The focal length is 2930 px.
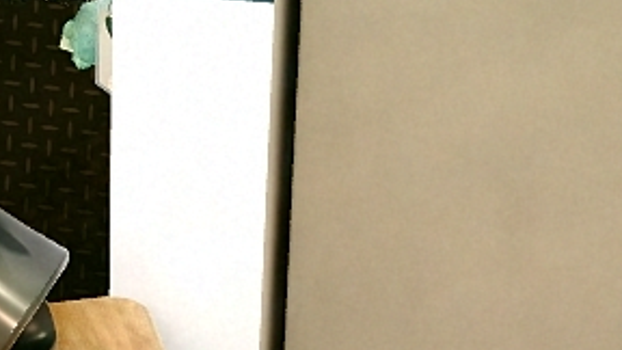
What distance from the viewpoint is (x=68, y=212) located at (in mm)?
3929

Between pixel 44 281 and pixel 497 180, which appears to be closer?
pixel 44 281

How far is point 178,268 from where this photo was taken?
282.8 cm

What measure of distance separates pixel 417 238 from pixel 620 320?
215 millimetres

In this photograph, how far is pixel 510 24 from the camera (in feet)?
8.821

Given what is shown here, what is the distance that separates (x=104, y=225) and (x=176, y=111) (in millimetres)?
1210

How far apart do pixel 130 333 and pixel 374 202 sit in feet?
0.869

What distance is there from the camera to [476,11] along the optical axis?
2.686 metres

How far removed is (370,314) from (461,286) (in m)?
0.097

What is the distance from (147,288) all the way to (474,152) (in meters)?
0.347

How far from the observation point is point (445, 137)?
2761 mm

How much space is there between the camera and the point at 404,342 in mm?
2891

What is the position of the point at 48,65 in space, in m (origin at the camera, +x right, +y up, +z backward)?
(-0.348, 0.145, -3.899)

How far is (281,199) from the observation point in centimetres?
294.7

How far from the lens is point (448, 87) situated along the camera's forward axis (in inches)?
107.55

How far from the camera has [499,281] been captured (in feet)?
9.317

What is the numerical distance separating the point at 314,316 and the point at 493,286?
0.598 feet

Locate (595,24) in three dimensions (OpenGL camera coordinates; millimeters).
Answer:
(260, 137, -2678)

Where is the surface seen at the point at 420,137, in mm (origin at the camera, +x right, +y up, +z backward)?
(103, 36, -2764)
